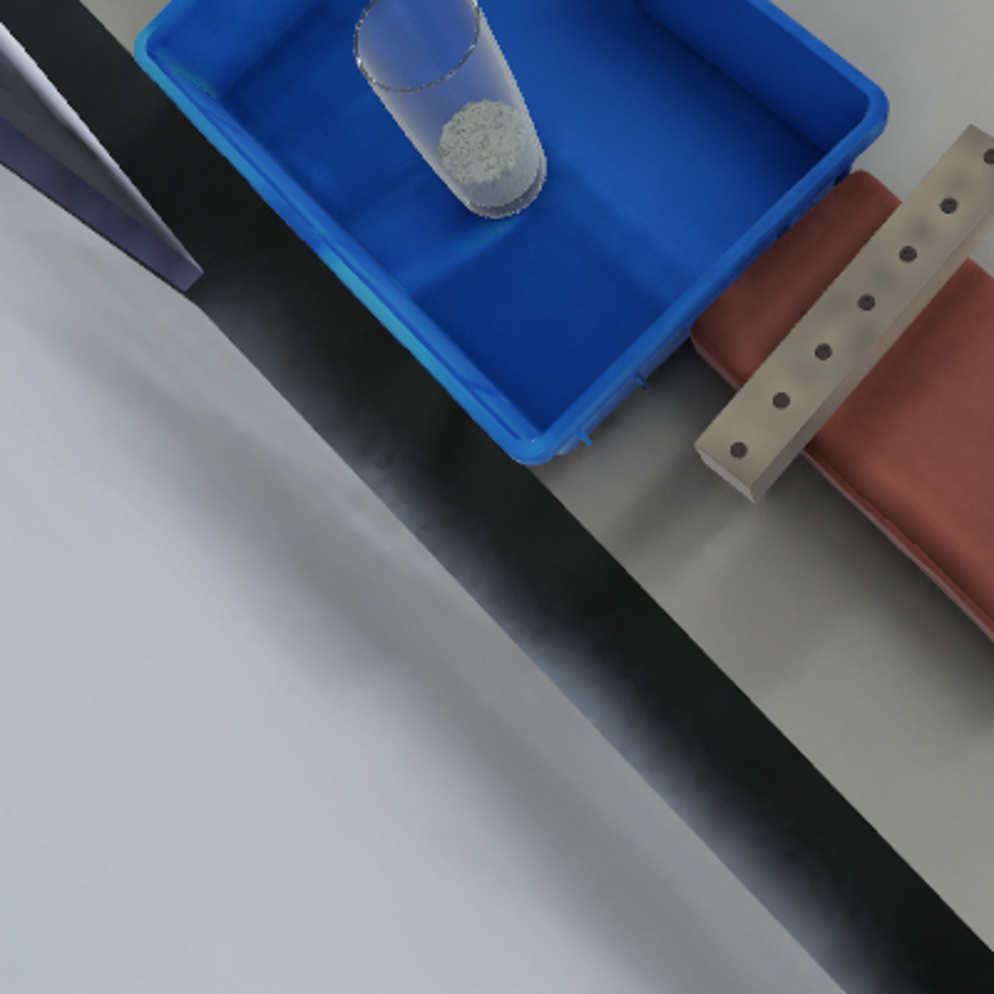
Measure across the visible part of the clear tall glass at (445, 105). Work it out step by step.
Physical size ≈ 5.9 cm
Edge pixels: (403, 127), (511, 72)
Size in pixels = sqrt((511 - 403)^2 + (127 - 72)^2) = 121 px
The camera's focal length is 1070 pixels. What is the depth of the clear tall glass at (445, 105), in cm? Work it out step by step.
Depth = focal length * physical size / size in pixels = 1070 * 5.9 / 121 = 52.2 cm
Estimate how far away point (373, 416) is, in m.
1.471
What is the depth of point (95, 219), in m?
1.396
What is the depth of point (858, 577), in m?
0.512
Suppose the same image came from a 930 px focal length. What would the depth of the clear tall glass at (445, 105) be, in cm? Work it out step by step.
Depth = focal length * physical size / size in pixels = 930 * 5.9 / 121 = 45.3 cm
